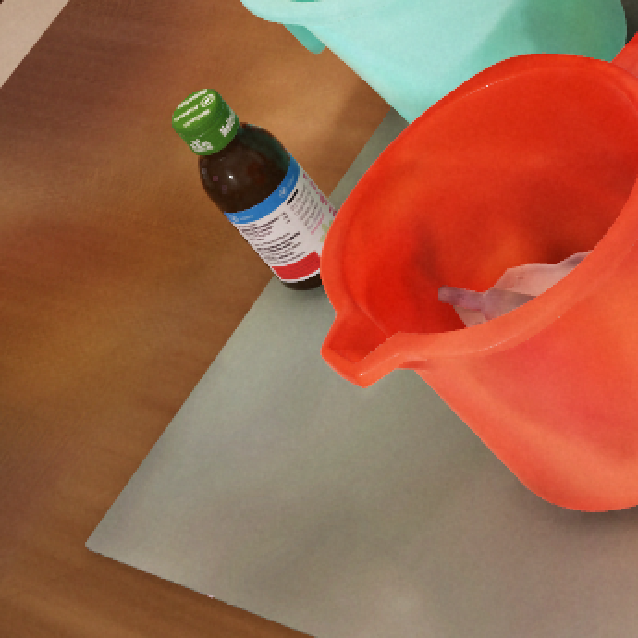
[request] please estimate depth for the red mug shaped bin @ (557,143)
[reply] 37.3in.
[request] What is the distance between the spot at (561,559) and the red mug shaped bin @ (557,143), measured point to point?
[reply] 5.6in.
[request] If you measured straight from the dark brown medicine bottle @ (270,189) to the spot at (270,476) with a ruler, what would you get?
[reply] 4.4in.
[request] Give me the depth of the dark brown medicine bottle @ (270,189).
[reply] 42.1in.
